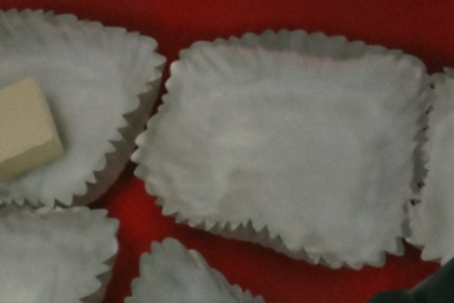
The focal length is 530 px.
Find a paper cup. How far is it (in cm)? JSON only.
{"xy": [302, 123], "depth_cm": 17.9}
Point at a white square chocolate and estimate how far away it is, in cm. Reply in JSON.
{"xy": [5, 124], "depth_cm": 18.0}
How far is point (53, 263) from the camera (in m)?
0.17
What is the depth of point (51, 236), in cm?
17.3
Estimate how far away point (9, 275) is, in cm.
17.6
